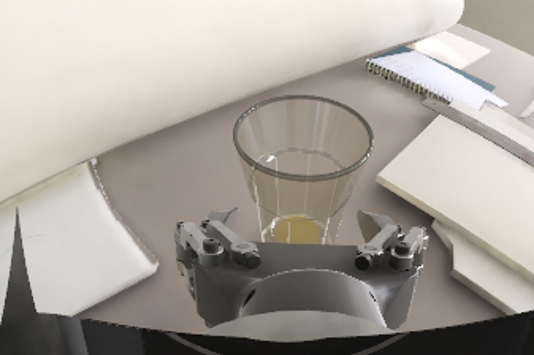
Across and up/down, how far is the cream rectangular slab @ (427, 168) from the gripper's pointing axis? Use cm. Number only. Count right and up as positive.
13.9, 1.7
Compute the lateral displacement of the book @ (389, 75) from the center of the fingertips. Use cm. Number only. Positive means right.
15.8
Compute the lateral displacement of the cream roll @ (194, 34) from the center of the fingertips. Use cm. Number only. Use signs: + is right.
-9.7
